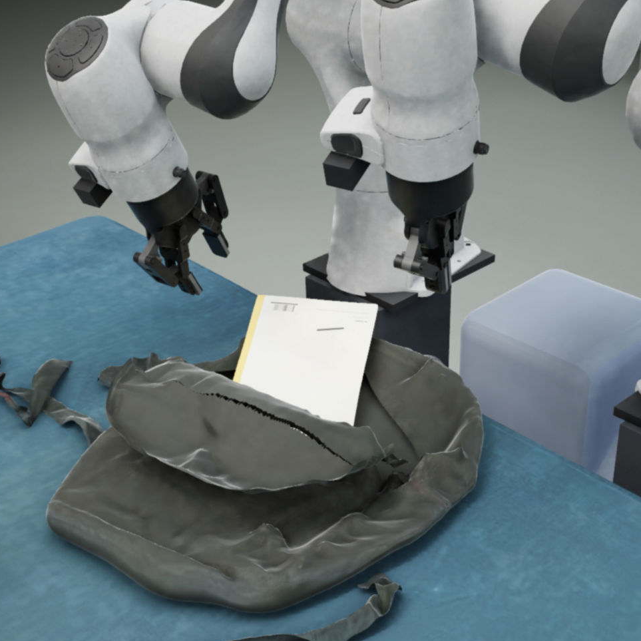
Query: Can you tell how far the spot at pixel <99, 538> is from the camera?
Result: Around 994 millimeters.
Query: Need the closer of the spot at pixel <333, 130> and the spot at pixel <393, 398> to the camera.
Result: The spot at pixel <333, 130>, I think.
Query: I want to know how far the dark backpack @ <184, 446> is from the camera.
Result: The camera is 1054 millimeters from the dark backpack @ <184, 446>.
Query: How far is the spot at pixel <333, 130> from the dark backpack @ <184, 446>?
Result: About 332 millimeters.
